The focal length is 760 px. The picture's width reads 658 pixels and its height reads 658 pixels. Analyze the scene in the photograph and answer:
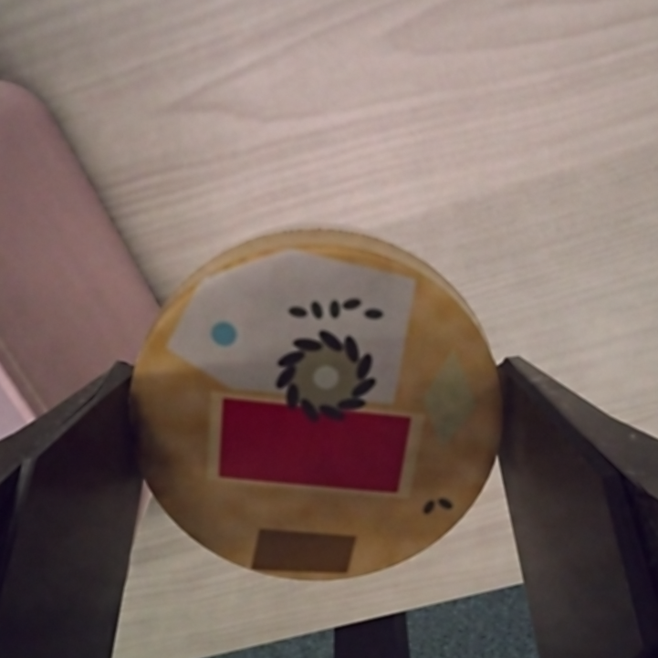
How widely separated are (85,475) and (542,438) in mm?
69

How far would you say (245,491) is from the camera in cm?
14.2

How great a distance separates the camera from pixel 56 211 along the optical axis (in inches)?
10.07

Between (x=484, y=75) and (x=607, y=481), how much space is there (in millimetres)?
222

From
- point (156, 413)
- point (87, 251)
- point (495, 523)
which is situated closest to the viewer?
point (156, 413)

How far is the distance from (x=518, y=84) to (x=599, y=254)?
0.08 metres

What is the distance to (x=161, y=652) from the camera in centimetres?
39.0

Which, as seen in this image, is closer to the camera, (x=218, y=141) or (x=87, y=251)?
(x=87, y=251)

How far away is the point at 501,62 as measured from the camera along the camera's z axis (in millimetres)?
278

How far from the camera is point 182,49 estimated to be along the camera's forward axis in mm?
279

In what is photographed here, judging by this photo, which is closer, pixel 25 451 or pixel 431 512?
pixel 25 451

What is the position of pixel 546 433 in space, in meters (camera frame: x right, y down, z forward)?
(0.033, 0.016, 0.113)

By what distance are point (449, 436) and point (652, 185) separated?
0.662 ft

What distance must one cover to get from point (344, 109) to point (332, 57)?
0.02m

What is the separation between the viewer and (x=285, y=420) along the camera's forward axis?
0.14 m

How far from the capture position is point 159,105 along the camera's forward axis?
11.28 inches

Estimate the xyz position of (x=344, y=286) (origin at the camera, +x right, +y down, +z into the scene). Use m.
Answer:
(0.003, -0.007, 0.129)

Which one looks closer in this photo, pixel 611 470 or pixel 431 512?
pixel 611 470

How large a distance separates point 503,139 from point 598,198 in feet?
0.15

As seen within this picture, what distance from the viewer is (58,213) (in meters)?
0.26

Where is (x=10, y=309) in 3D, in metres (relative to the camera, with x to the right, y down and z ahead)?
(-0.086, -0.005, 0.205)

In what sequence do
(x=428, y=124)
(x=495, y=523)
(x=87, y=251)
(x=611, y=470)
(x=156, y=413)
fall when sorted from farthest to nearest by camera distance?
1. (x=495, y=523)
2. (x=428, y=124)
3. (x=87, y=251)
4. (x=156, y=413)
5. (x=611, y=470)

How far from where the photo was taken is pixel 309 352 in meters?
0.13
